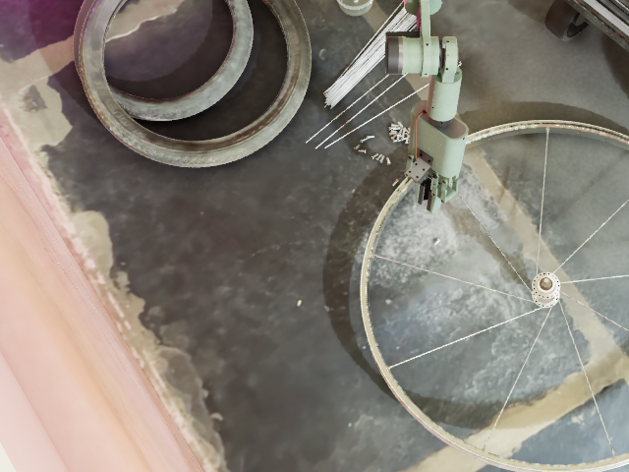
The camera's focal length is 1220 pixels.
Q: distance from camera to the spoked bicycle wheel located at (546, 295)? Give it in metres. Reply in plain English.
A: Along the camera's viewing axis, the spoked bicycle wheel located at (546, 295) is 2.01 m out.
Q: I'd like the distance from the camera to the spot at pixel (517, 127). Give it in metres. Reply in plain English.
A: The z-distance from the camera to the spot at pixel (517, 127) is 2.18 m.
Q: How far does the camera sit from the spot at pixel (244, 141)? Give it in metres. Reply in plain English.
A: The spot at pixel (244, 141) lies at roughly 2.20 m from the camera.
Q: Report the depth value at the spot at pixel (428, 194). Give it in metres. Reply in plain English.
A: The estimated depth of the spot at pixel (428, 194) from the camera is 2.08 m.
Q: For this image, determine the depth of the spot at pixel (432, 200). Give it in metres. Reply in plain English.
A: The camera's distance to the spot at pixel (432, 200) comes out to 2.05 m.
